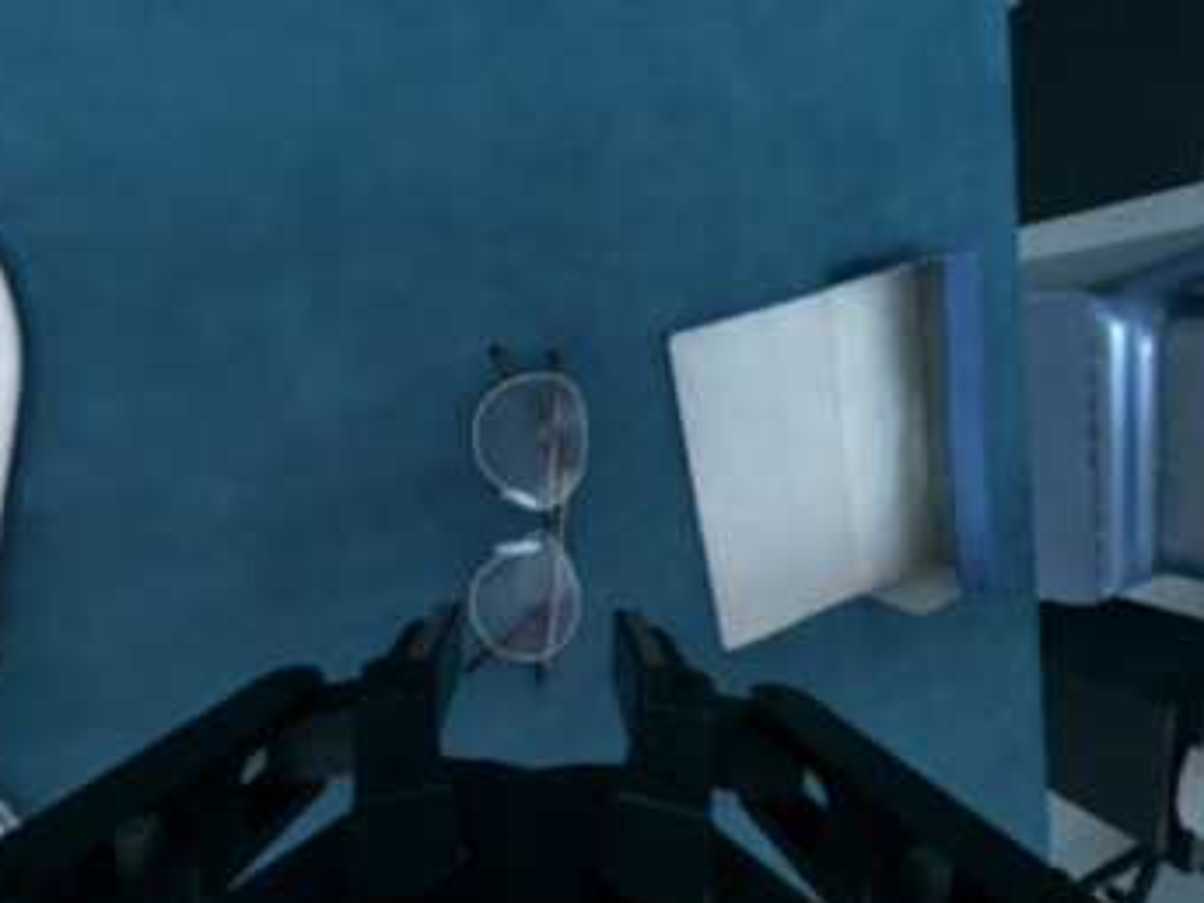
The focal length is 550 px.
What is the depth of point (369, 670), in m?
0.113
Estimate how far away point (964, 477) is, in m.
0.257
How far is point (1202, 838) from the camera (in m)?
0.434
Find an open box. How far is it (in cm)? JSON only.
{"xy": [792, 470], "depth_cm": 26.4}
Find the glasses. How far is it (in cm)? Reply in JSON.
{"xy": [526, 603], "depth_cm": 22.3}
